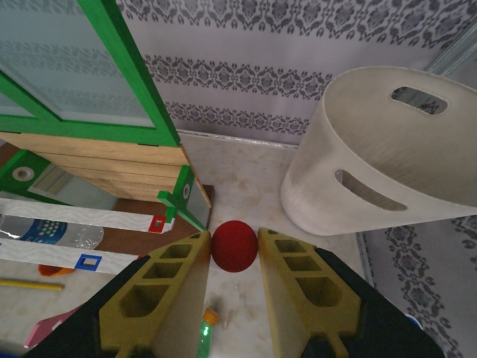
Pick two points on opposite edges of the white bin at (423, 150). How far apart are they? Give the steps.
Physical size ≈ 28.2 cm
Edge pixels: (378, 65), (378, 228)
Apparent size = 228 − 65 = 163 px
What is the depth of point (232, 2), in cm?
28.8
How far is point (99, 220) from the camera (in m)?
0.193
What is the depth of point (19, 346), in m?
0.300
